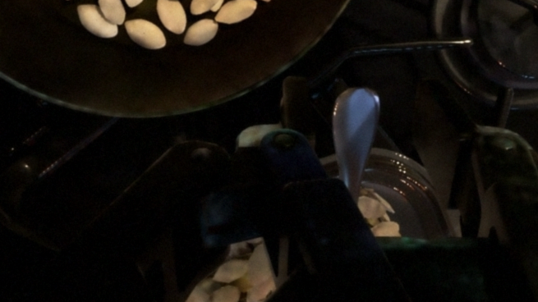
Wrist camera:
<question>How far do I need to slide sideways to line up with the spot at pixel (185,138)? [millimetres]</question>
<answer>68 left</answer>
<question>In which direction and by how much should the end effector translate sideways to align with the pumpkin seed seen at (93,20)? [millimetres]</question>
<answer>108 left</answer>
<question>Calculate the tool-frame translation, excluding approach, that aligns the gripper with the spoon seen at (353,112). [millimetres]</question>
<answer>0 left; 5 down</answer>
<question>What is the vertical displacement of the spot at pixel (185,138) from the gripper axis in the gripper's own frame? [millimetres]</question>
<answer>58 down</answer>
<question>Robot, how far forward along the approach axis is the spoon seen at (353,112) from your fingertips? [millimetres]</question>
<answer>6</answer>
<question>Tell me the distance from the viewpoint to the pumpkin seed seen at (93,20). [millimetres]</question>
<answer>254</answer>
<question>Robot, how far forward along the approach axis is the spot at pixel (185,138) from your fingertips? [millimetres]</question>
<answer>84</answer>
